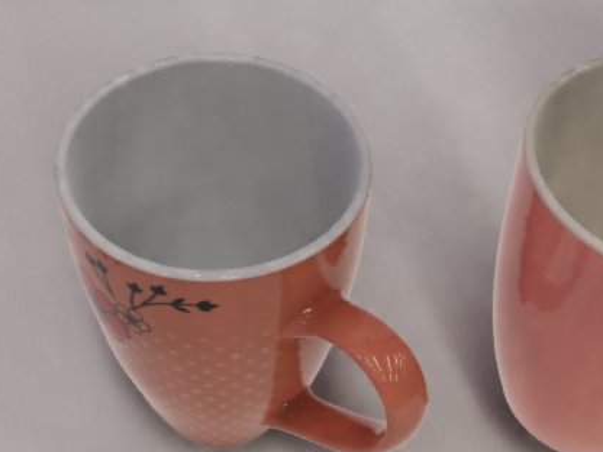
Verify: width of the orange mug at column 179, row 257 > 0.1 m? no
Measure the orange mug at column 179, row 257 for me, longest side. Round it. 0.11 m
please estimate depth for the orange mug at column 179, row 257
Round it. 0.38 m
